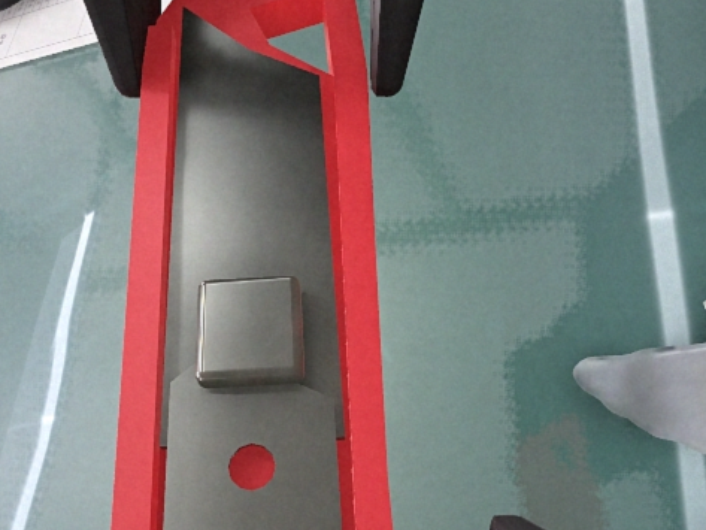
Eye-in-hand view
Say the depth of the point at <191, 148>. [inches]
4.0 in
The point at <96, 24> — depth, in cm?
9.8 cm
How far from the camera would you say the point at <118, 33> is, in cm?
9.9 cm
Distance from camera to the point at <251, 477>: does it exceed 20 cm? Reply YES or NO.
NO
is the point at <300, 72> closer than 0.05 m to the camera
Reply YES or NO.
NO
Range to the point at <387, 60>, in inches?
4.0 in
